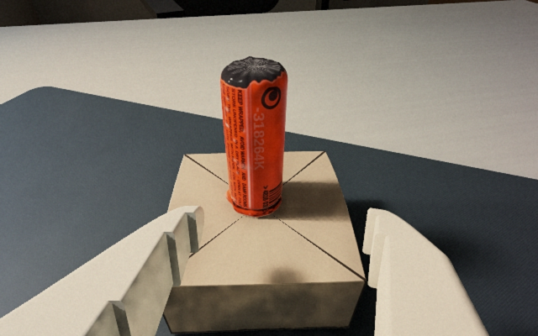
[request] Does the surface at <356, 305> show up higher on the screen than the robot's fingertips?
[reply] no
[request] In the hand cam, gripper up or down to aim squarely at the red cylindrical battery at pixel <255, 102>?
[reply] up
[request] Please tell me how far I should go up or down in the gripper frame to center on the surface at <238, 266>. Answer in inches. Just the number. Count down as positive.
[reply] +0.9
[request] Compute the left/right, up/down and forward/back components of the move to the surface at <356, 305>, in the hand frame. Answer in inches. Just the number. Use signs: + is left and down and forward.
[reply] (-1.2, +1.5, +0.2)
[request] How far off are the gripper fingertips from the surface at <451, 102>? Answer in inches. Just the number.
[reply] 9.2
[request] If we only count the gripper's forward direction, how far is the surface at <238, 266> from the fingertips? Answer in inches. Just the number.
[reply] 0.2
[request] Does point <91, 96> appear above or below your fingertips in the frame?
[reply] above
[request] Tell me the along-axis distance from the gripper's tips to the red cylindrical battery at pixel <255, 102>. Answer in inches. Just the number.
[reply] 0.4
